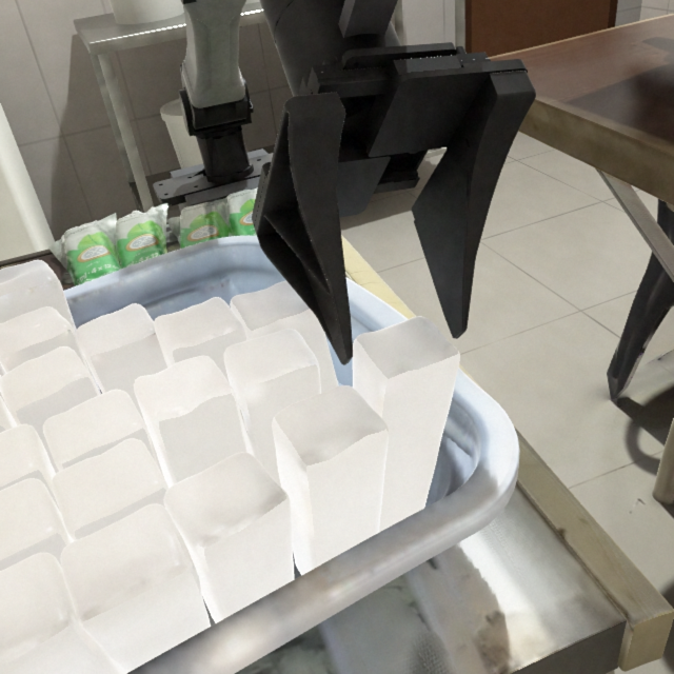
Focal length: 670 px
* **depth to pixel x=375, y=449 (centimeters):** 28
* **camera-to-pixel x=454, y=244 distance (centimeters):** 32
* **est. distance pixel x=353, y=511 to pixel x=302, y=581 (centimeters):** 4
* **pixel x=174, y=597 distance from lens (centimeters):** 24
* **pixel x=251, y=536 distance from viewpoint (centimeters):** 25
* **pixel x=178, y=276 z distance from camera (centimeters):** 53
